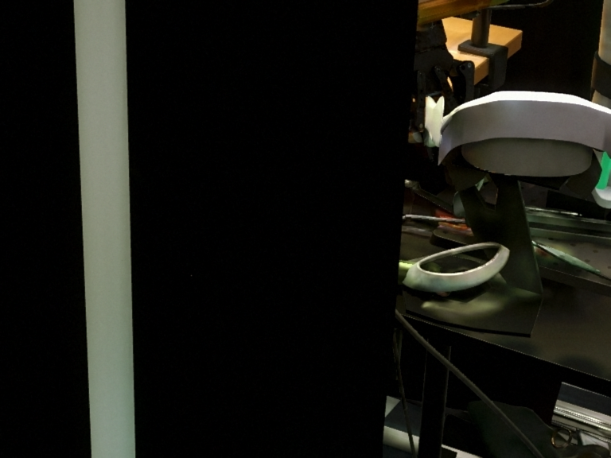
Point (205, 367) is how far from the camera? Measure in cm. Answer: Depth: 105.4 cm.
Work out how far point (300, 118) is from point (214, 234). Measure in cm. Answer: 11.0 cm or so.
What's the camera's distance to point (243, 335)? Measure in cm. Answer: That's 102.9 cm.
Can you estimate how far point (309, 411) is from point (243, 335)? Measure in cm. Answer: They're about 7.6 cm apart.
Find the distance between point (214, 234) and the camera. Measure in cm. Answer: About 100.1 cm from the camera.
